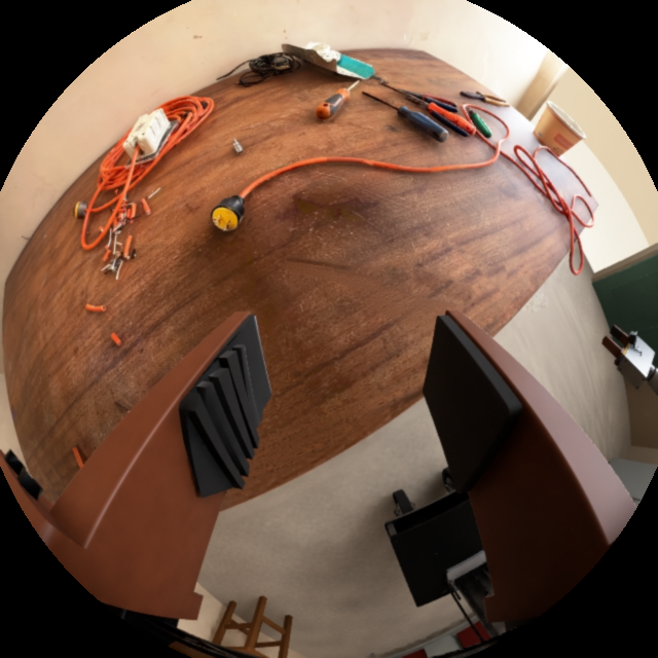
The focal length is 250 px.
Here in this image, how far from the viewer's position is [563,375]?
102.5 centimetres

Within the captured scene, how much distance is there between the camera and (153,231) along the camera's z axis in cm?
27.2

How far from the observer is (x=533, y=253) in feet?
0.907

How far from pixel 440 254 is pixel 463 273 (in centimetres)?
3.7

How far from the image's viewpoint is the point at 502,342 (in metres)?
1.054

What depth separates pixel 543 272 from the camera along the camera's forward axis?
0.271m

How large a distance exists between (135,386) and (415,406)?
1.026 metres

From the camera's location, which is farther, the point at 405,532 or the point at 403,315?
the point at 405,532

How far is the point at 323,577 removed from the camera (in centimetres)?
82.9

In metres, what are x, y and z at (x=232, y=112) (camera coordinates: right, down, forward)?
(-0.188, -0.422, 0.320)

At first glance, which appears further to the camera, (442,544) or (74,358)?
(442,544)

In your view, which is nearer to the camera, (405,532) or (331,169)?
(331,169)

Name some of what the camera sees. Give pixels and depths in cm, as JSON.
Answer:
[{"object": "blue handled screwdriver", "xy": [439, 135], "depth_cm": 28.2}]

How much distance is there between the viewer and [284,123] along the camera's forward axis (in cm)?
31.0

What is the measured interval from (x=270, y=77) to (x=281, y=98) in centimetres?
14.6

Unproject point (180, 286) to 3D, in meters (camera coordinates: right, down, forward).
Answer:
(-0.181, -0.052, 0.258)

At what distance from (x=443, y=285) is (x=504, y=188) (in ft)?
0.838

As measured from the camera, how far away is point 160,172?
0.294m
